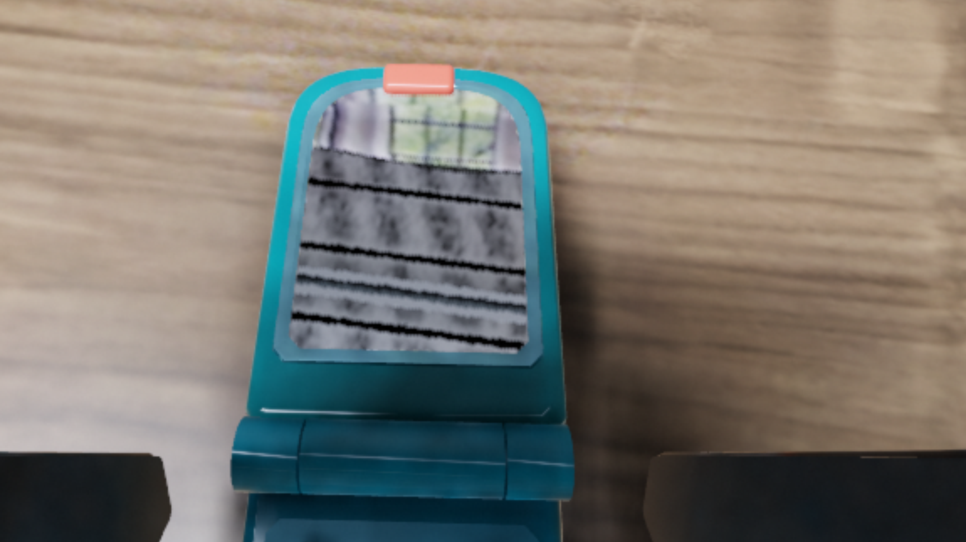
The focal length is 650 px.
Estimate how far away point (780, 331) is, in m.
0.131
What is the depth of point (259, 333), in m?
0.107
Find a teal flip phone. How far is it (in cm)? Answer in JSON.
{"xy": [452, 301], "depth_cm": 10.9}
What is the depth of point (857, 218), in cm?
14.1
